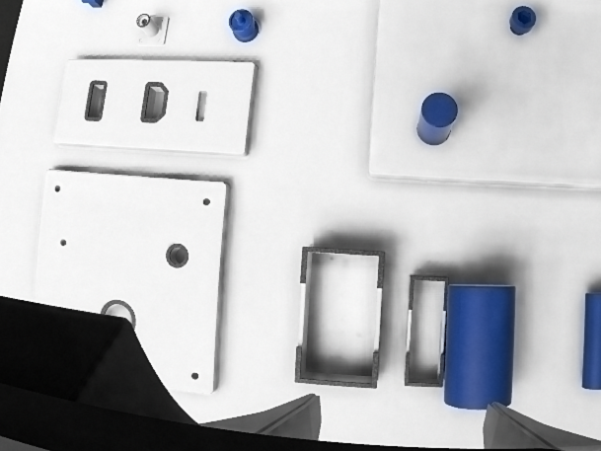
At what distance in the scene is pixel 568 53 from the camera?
0.923ft

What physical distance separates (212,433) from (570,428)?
0.295m

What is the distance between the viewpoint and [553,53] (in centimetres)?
28.3

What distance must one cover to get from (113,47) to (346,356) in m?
0.218

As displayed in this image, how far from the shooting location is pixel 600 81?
27.8 centimetres

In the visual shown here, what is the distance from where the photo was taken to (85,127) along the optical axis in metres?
0.322

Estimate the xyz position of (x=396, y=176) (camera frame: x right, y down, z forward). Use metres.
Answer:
(0.047, -0.024, 0.292)

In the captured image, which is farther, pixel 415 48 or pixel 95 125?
pixel 95 125

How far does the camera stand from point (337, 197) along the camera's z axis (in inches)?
12.09

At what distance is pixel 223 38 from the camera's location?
1.058 feet

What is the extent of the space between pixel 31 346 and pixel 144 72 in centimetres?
29.2

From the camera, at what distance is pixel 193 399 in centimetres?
31.0

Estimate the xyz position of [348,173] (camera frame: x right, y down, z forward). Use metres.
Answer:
(0.025, -0.027, 0.307)

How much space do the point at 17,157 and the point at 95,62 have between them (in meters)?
0.076

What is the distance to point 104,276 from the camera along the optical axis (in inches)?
12.34
